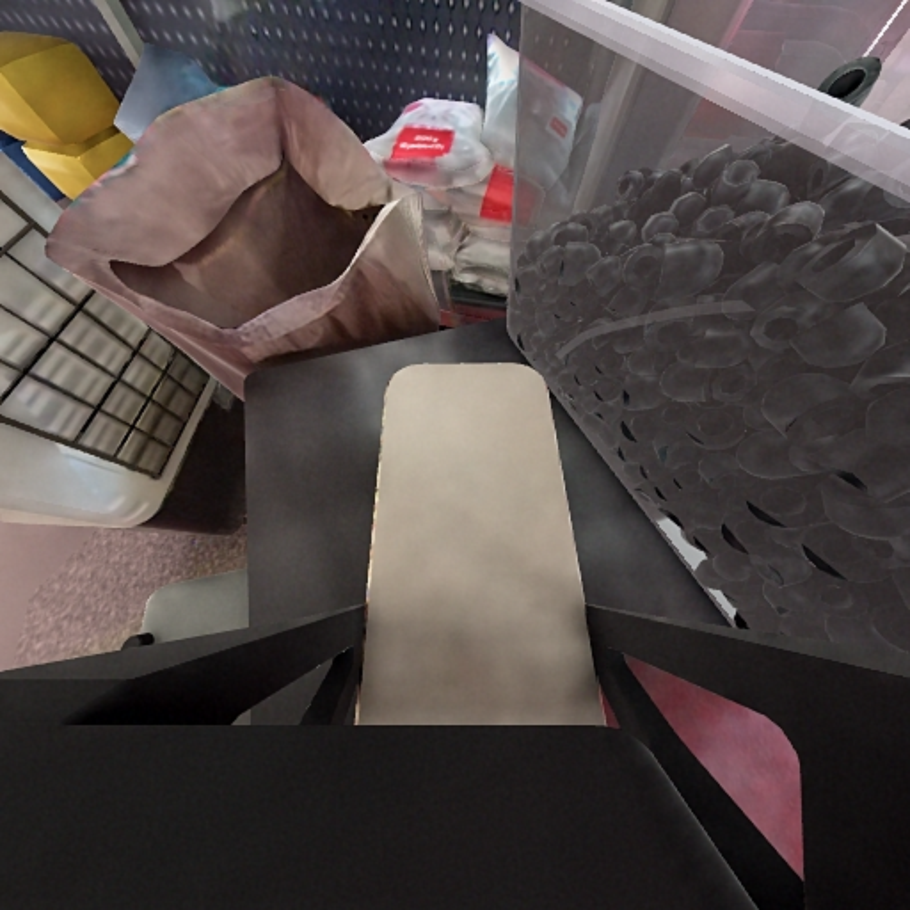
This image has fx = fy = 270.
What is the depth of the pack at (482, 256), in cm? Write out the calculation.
Physical size ≈ 8.0 cm
Edge pixels: (479, 275), (486, 238)
Size in the image = √((486 - 479)² + (275 - 238)²) = 38 px
Distance from the camera = focal length · physical size / size in the image = 270 · 8.0 / 38 = 56.8 cm
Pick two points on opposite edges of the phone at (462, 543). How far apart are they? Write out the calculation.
Physical size ≈ 7.2 cm
Edge pixels: (371, 543), (575, 543)
Size in the image = 575 - 371 = 204 px
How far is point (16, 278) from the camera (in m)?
0.363
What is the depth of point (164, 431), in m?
0.558
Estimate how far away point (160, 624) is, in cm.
60.0
